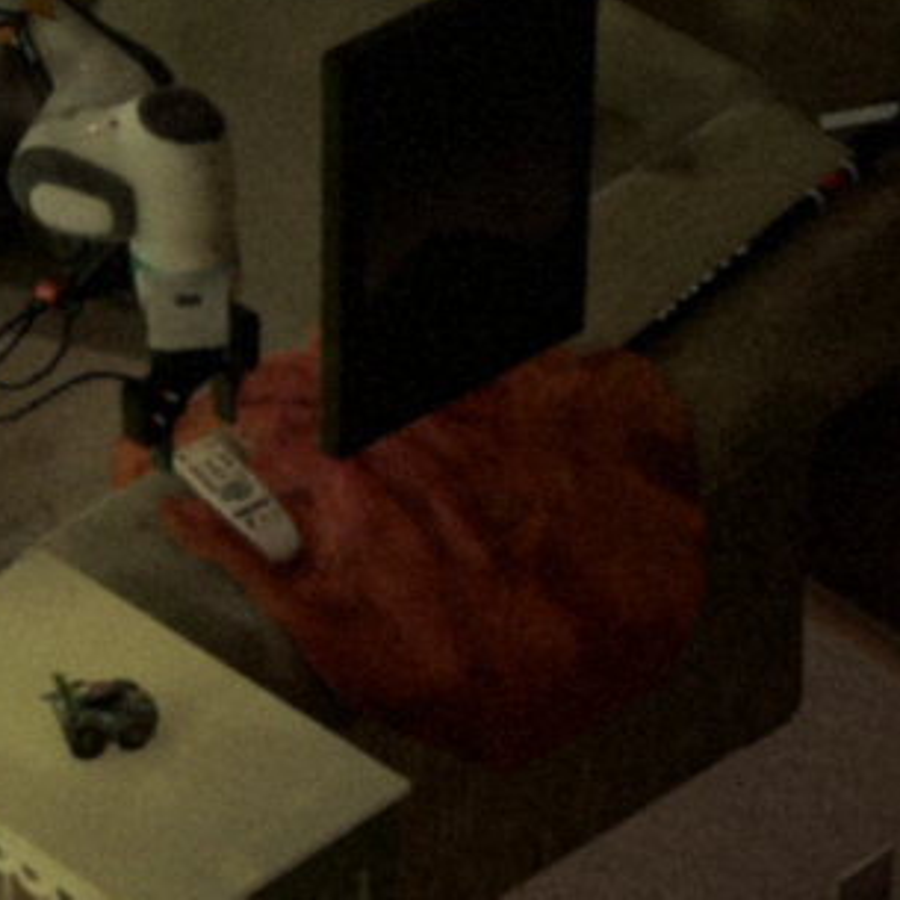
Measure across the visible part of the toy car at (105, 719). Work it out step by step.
Actual size ~ 7.9 cm
Opposite edges: (56, 715), (155, 724)
Size in pixels = sqrt((155 - 56)**2 + (724 - 715)**2) = 99 px
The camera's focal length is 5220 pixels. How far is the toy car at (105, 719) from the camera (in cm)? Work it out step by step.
Depth = focal length * actual size / size in pixels = 5220 * 7.9 / 99 = 416.5 cm
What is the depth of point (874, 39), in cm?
501.1
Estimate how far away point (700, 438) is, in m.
4.640
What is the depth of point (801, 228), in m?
4.756
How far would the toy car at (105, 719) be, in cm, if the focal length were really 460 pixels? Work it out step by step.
Depth = focal length * actual size / size in pixels = 460 * 7.9 / 99 = 36.7 cm
